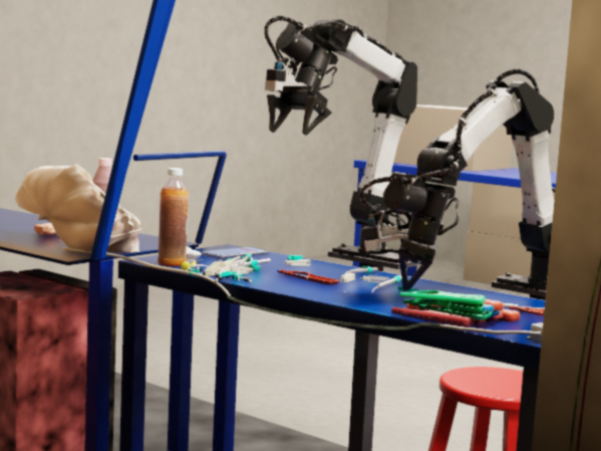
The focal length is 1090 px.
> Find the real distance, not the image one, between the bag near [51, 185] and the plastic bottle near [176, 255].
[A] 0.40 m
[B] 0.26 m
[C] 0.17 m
[A] 0.40 m
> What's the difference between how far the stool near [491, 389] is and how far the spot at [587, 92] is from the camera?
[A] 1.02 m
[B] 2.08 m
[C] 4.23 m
[A] 1.02 m
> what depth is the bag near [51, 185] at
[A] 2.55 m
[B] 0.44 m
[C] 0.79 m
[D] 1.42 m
[A] 2.55 m
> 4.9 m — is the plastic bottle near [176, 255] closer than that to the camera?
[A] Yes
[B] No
[A] Yes
